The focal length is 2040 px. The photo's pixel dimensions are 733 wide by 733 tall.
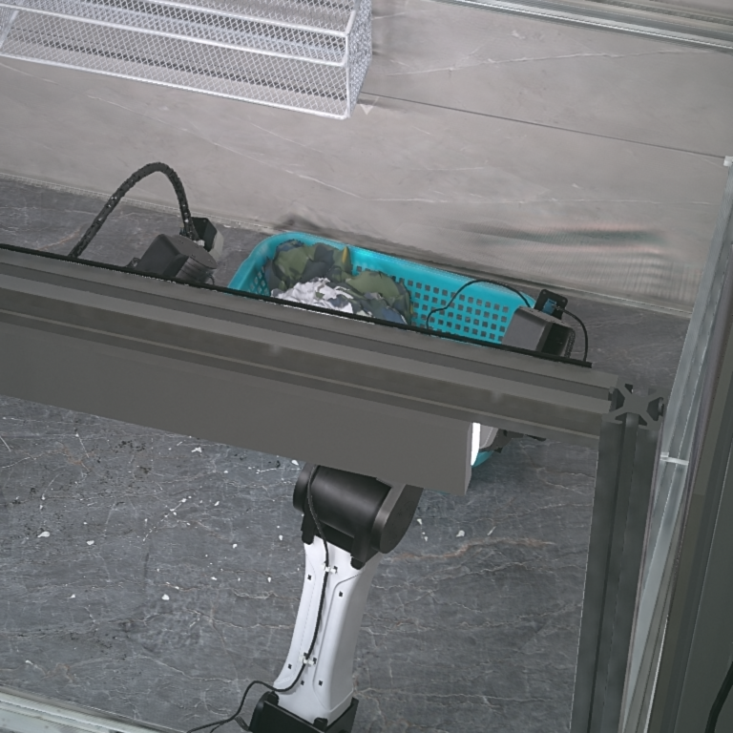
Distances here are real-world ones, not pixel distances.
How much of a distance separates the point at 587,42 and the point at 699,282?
1.199 feet

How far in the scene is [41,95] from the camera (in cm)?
252.5

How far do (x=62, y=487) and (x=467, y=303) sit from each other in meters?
0.50

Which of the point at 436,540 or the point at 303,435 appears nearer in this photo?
the point at 303,435

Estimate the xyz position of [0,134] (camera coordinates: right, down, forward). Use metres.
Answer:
(-0.465, -0.296, 2.595)

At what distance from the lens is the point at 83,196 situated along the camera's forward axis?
8.462 ft

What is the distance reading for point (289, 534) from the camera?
2221 mm

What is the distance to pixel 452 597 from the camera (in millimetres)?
2164

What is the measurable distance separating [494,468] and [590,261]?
1.072ft

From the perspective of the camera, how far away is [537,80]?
2285 mm

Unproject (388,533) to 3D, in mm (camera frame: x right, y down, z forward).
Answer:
(19, 144, 1764)

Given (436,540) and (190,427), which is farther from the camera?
(436,540)

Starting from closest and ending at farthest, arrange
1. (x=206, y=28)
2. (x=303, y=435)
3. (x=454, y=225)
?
(x=303, y=435)
(x=206, y=28)
(x=454, y=225)

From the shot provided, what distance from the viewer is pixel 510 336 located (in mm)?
2020

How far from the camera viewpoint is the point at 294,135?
2451 millimetres

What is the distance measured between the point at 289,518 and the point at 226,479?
0.296 feet

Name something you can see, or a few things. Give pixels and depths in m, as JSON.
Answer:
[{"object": "teal plastic basket", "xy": [450, 279], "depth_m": 2.331}, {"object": "white wire mesh basket", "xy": [117, 25], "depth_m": 2.224}]

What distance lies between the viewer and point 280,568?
2.19 meters
